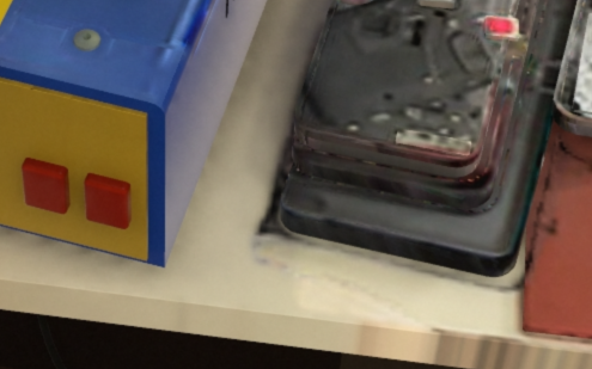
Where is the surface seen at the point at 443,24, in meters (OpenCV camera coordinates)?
(0.051, -0.055, 0.658)

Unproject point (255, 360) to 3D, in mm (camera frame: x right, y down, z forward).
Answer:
(-32, 136, 1481)

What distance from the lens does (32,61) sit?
554mm

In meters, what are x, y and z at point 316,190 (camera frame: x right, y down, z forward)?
(0.007, 0.002, 0.632)

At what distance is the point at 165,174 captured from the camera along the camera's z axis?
0.573 m

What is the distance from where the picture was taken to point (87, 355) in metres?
1.503

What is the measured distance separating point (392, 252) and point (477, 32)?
0.086 metres

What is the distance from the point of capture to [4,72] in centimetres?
55.4

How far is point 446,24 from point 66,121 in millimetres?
158

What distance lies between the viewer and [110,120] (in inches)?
21.89

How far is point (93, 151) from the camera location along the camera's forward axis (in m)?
0.570

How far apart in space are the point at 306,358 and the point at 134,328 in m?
0.134

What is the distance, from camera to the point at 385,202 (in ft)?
2.064

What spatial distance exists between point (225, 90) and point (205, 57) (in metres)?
0.053

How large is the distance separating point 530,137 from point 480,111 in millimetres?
24

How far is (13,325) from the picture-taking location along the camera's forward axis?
148.2 centimetres

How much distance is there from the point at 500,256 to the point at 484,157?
1.40 inches

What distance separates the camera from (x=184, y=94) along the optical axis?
572 mm
